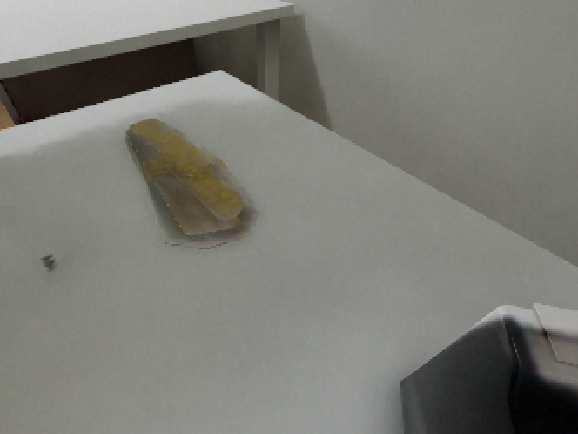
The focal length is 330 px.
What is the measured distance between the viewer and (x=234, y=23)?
0.558 m

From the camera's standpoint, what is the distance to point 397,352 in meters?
0.137

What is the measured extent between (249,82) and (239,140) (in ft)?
2.331

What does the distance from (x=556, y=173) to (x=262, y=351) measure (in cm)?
48.0

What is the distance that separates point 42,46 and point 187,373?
543 mm

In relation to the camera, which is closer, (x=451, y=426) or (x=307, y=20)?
(x=451, y=426)

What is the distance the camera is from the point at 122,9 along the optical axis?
0.586 meters

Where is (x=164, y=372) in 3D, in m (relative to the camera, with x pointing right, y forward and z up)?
(-0.049, 0.122, -0.057)

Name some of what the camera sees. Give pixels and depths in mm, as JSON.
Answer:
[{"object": "translucent yellow-brown scrap", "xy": [209, 182], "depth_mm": 192}]

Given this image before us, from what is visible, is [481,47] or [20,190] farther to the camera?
[481,47]

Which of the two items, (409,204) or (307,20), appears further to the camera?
(307,20)

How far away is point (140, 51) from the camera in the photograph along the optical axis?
82.4cm

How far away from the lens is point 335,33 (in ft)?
1.961

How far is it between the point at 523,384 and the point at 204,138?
22.2 cm

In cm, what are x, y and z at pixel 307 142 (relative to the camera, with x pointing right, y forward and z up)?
(0.8, 24.1, 5.6)

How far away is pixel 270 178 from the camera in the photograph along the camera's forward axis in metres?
0.208

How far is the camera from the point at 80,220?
0.171m

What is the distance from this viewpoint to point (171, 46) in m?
0.877
